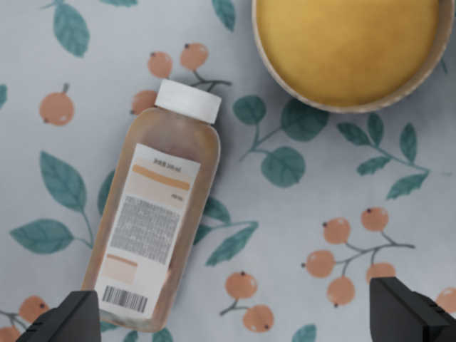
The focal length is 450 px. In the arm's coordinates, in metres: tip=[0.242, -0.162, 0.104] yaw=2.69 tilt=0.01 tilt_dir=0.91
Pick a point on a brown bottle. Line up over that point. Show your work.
Brown bottle: at (158, 180)
Going straight down, the gripper lands at: (227, 202)
Error right in the image ≈ -0.043 m
Error up in the image ≈ 0.024 m
Image right, in the arm's axes = (cos(yaw), sin(yaw)) = (cos(2.69), sin(2.69)) = (-0.900, 0.436)
Image up, in the arm's axes = (-sin(yaw), cos(yaw)) = (-0.436, -0.900)
Move = error right × image right + error up × image up = -0.043 × (-0.900, 0.436) + 0.024 × (-0.436, -0.900) = (0.028, -0.040) m
Target = tip + move = (0.242, -0.162) + (0.028, -0.040) = (0.270, -0.202) m
Distance to move = √(0.028² + (-0.040)²) = 0.049 m
Lined up already (within 0.02 m)? 0.049 ≥ 0.02, so no
